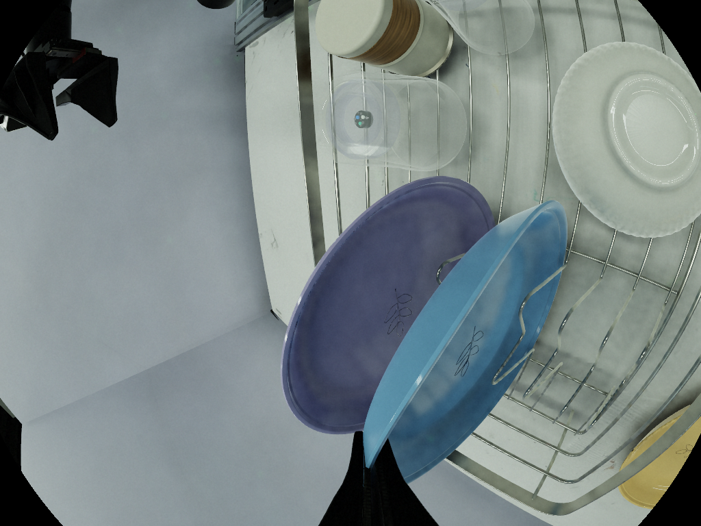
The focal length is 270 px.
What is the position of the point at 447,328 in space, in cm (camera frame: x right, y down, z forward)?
(2.7, 1.8, 6.9)

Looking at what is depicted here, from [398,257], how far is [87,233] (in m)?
0.632

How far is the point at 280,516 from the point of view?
306 mm

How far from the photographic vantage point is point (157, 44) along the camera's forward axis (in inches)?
12.49

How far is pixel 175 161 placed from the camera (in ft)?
1.539

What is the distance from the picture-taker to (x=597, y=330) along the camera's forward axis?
15.5cm

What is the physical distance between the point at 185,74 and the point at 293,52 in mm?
285

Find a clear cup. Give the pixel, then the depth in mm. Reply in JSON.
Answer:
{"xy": [422, 131], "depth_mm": 149}

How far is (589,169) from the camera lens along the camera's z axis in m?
0.087

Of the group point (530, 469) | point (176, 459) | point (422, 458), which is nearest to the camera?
point (422, 458)

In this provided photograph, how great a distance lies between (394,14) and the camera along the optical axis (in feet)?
0.359

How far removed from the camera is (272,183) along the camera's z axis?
0.490 metres

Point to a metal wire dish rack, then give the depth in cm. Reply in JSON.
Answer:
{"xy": [461, 460], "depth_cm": 18.5}

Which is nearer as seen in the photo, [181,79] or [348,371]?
[348,371]

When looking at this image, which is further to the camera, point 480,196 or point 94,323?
point 94,323

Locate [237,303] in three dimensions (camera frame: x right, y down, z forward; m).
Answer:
(-0.316, 0.112, 0.703)

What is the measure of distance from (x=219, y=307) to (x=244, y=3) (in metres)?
0.760

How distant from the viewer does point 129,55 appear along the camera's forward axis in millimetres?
290

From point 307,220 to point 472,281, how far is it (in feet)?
1.264
